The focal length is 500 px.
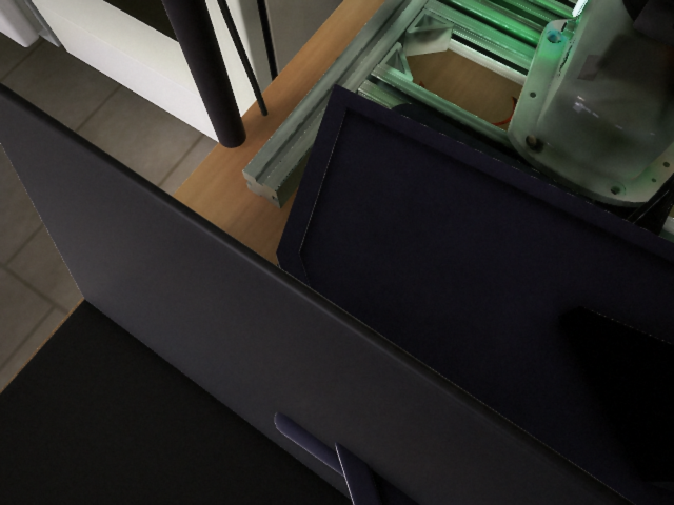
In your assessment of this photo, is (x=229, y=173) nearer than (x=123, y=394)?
No

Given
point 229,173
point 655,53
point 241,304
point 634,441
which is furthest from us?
point 229,173

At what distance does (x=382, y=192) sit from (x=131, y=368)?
0.866 ft

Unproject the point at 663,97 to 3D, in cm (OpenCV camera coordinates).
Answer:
(25.7, -12.2, 39.5)

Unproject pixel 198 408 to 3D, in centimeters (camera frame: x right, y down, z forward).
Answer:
(-11.6, 13.2, 42.3)

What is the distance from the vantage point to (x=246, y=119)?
21.48 inches

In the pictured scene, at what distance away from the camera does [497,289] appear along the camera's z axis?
0.355 meters

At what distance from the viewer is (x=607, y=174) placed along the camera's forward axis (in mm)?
448

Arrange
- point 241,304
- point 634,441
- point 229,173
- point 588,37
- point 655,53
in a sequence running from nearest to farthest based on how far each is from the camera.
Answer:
point 241,304 → point 634,441 → point 655,53 → point 588,37 → point 229,173

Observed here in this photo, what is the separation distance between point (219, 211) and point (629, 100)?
37.6 centimetres

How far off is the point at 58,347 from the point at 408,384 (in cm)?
36.0

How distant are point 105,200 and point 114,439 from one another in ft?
0.802

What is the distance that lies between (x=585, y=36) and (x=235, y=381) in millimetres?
398

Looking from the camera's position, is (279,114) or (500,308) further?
(279,114)

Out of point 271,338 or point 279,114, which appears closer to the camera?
point 271,338

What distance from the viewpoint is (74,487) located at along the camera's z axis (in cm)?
40.2

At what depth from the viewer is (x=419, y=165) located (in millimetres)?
390

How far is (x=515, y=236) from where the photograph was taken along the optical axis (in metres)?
0.369

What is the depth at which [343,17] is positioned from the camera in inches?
23.47

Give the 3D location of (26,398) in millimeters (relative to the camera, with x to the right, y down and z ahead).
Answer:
(-263, 124, 427)

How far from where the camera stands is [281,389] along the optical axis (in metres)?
0.310

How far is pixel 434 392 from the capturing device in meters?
0.202

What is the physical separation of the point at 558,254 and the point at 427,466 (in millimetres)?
189
